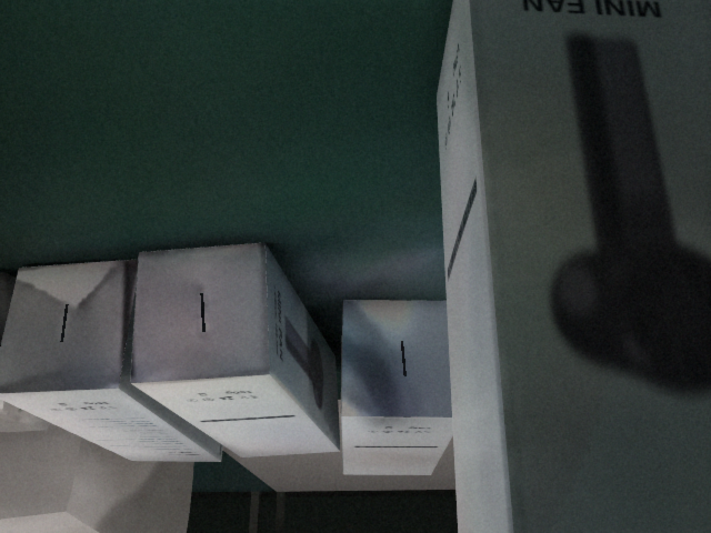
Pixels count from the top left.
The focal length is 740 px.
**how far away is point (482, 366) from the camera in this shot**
17.0 cm

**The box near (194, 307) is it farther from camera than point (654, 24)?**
yes

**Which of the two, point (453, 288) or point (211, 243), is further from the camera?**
point (211, 243)

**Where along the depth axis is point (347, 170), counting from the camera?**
31.4 cm

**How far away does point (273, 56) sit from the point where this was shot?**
25.1 cm

